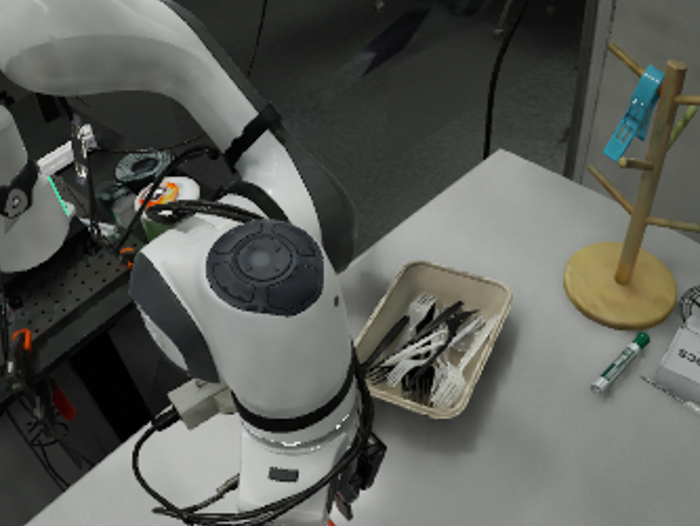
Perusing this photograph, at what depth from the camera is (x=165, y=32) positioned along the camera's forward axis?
0.441 metres

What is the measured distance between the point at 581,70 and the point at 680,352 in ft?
3.156

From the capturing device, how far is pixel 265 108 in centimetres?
48.0

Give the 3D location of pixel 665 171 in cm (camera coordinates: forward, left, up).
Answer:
(151.1, -78.1, 23.6)

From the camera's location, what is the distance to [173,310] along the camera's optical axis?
415mm

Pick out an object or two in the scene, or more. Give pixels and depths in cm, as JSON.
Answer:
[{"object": "blue clip", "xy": [642, 97], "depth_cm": 68.1}, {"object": "wooden peg stand", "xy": [623, 289], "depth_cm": 85.4}, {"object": "beige tray", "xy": [440, 276], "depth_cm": 87.1}]

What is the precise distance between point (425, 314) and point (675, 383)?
331 millimetres

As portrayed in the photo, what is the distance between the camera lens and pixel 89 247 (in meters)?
0.992

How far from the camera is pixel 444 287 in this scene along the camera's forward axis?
2.861 ft

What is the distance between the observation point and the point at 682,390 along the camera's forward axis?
0.733 m

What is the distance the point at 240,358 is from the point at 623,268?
2.080ft

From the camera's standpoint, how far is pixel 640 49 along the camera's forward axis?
1.381 m

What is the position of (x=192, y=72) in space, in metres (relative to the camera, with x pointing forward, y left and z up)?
(0.460, 0.116, 0.138)

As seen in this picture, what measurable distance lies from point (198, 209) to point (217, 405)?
0.180 metres

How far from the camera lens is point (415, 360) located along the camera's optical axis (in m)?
0.786
